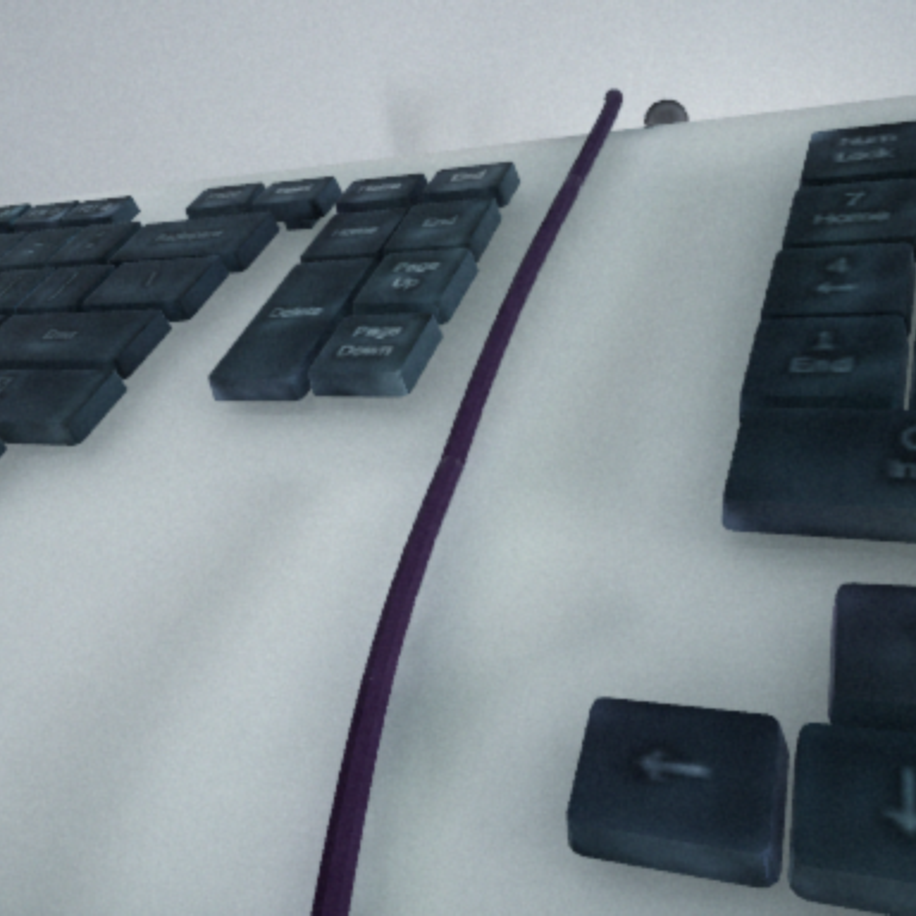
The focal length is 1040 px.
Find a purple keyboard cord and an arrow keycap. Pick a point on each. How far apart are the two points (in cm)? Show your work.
Purple keyboard cord: at (368, 735), depth ≈ 9.7 cm
Arrow keycap: at (709, 788), depth ≈ 8.2 cm
Difference in the image plane ≈ 2.6 cm
Depth difference = 9.7 - 8.2 = 1.5 cm
Straight-line distance = sqrt(difference in the image plane^2 + depth difference^2) = sqrt(2.6^2 + 1.5^2) = 3.0 cm
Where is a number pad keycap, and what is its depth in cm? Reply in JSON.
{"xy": [876, 452], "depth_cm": 10.4}
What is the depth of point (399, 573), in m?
0.114
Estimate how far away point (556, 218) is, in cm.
17.0
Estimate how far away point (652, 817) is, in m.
0.082
